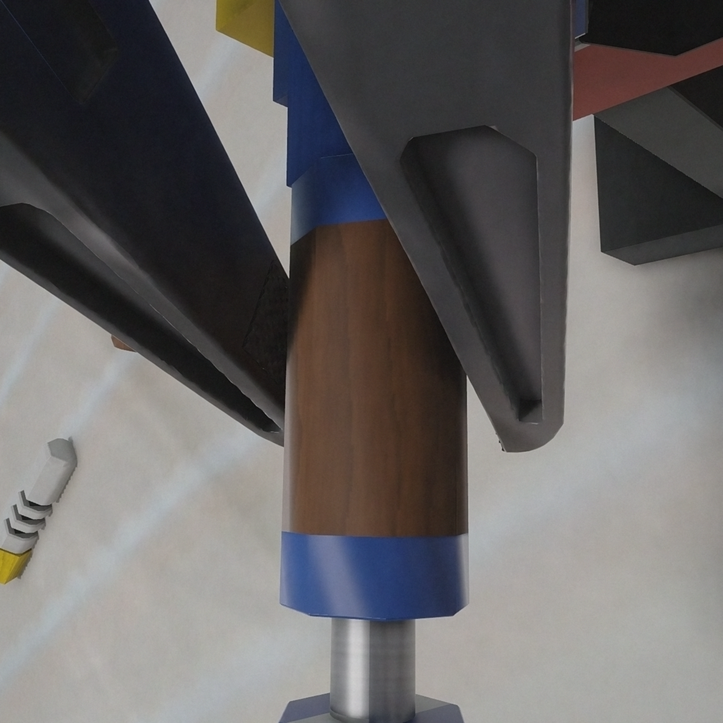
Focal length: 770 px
**Question:** Give me the range from the camera to the plug located at (x=33, y=505). Round it.
**Answer:** 16 inches

**Question:** distance camera point (x=310, y=380)
Round it.
**Answer:** 3 inches

**Question:** Could you work out the distance between point (x=349, y=501) and the plug located at (x=33, y=505)? Round it.
**Answer:** 14 inches

**Question:** How much distance separates the camera from point (x=238, y=487)? Round it.
**Answer:** 11 inches

**Question:** Please report the distance between the lens and point (x=486, y=523). Round it.
**Answer:** 8 inches

**Question:** Determine whether point (x=440, y=460) is positioned at a distance of less than 2 inches from the camera.
**Answer:** nope

**Question:** What's the distance from my viewpoint to point (x=69, y=365)? Round it.
**Answer:** 16 inches

**Question:** Please compare point (x=356, y=48) and point (x=349, y=501) and say which is nearer to the camera.
**Answer:** point (x=356, y=48)

